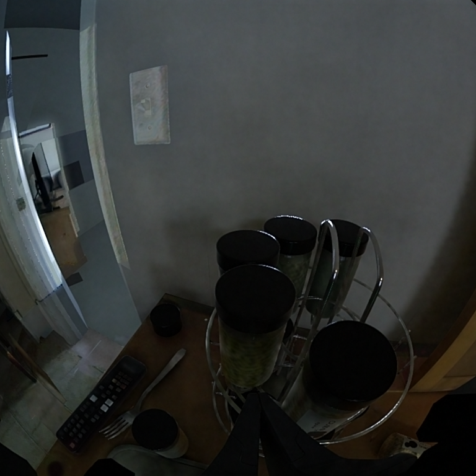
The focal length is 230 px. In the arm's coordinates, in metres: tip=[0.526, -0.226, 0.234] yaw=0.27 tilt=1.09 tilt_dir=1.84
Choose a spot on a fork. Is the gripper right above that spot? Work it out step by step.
Fork: at (127, 415)
Where the gripper would land: (240, 444)
Gap right in the image ≈ -0.145 m
Gap up in the image ≈ 0.032 m
Image right, in the arm's axes = (cos(yaw), sin(yaw)) = (cos(0.27), sin(0.27)) = (0.964, 0.267)
Image up, in the arm's axes = (-sin(yaw), cos(yaw)) = (-0.267, 0.964)
Move = gap right · image right + gap up · image up = -0.145 · (0.964, 0.267) + 0.032 · (-0.267, 0.964) = (-0.148, -0.008) m
Target = tip + move = (0.526, -0.226) + (-0.148, -0.008) = (0.378, -0.234) m
Length of the move = √((-0.148)² + (-0.008)²) = 0.148 m
Lined up (within 0.02 m)? 0.148 ≥ 0.02, so no
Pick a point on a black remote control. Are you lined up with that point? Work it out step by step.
Black remote control: at (121, 378)
Where the gripper would land: (240, 444)
Gap right in the image ≈ -0.157 m
Gap up in the image ≈ 0.080 m
Image right, in the arm's axes = (cos(yaw), sin(yaw)) = (cos(0.27), sin(0.27)) = (0.964, 0.267)
Image up, in the arm's axes = (-sin(yaw), cos(yaw)) = (-0.267, 0.964)
Move = gap right · image right + gap up · image up = -0.157 · (0.964, 0.267) + 0.080 · (-0.267, 0.964) = (-0.173, 0.035) m
Target = tip + move = (0.526, -0.226) + (-0.173, 0.035) = (0.353, -0.191) m
Length of the move = √((-0.173)² + 0.035²) = 0.177 m
Lined up (within 0.02 m)? 0.177 ≥ 0.02, so no
